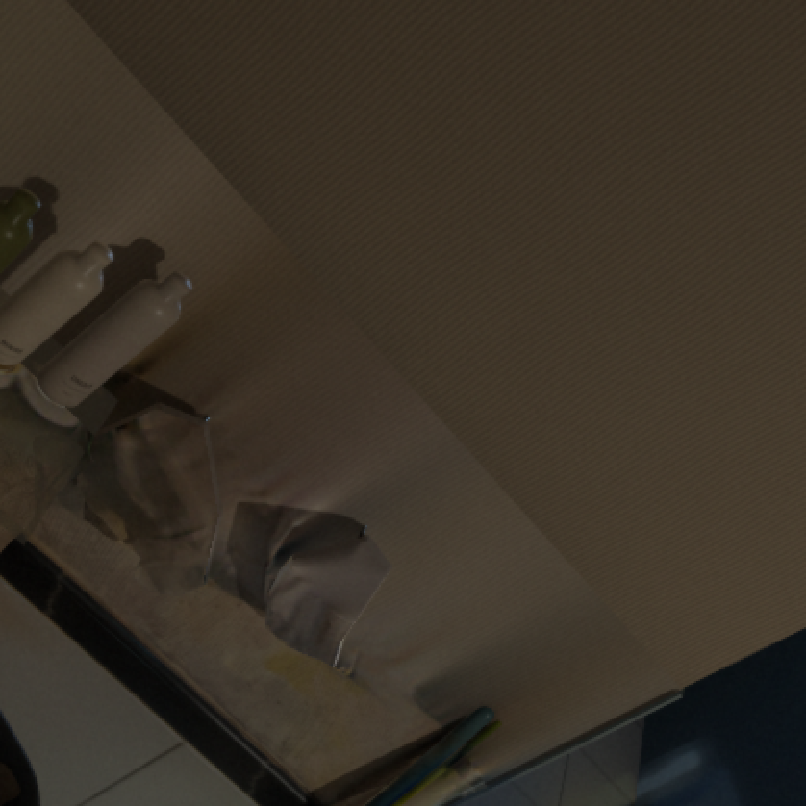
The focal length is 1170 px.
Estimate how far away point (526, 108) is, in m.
1.210
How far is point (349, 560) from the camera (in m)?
1.433
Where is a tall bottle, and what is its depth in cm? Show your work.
Location: (116, 339)
Endpoints: (100, 317), (134, 356)
Span in pixels = √((134 − 100)² + (356 − 317)²) = 52 px
Physical span ≈ 5.5 cm
Distance = focal length × physical span ÷ span in pixels = 1170 × 5.5 ÷ 52 = 123.8 cm
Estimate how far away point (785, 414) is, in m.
1.352
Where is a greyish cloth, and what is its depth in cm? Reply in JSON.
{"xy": [318, 597], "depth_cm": 145.3}
